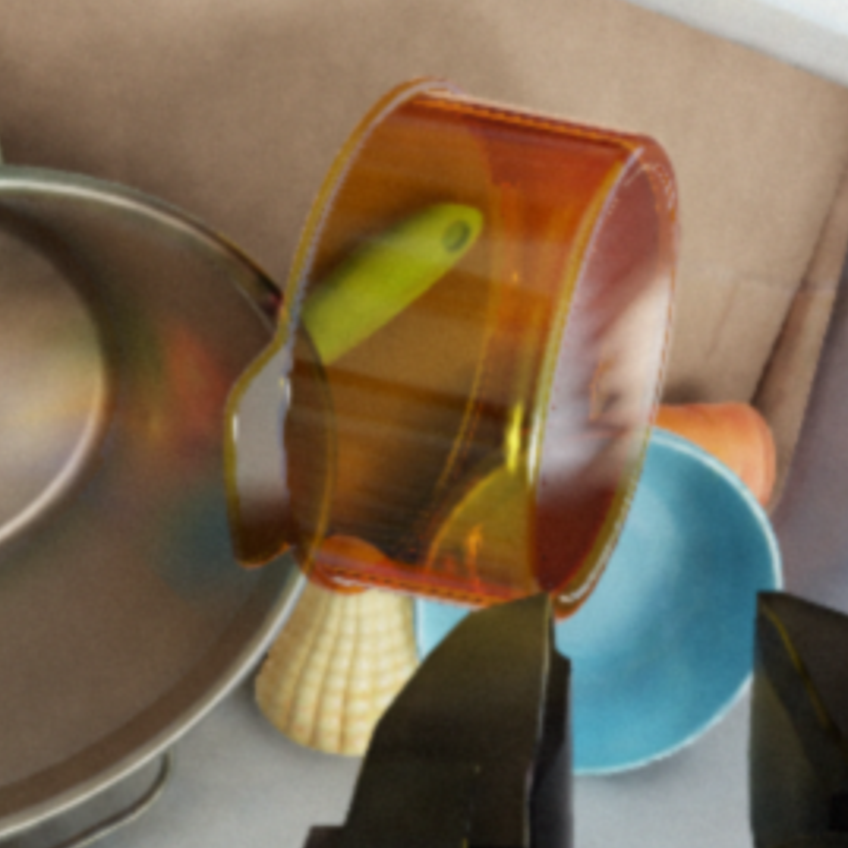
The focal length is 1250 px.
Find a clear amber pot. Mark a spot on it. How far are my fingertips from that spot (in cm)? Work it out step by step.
Where the fingertips would meet: at (660, 691), depth ≈ 14.1 cm
Clear amber pot: at (464, 408), depth ≈ 15.6 cm
Forward = object depth - fingertip depth = 15.6 - 14.1 = 1.5 cm
Right of the fingertips ≈ -2.4 cm
Down from the fingertips ≈ -3.2 cm
Straight-line distance = sqrt(forward^2 + right^2 + down^2) = sqrt(1.5^2 + (-2.4)^2 + (-3.2)^2) = 4.3 cm
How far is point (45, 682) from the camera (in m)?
0.19
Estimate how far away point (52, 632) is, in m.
0.19
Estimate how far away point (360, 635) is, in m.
0.23
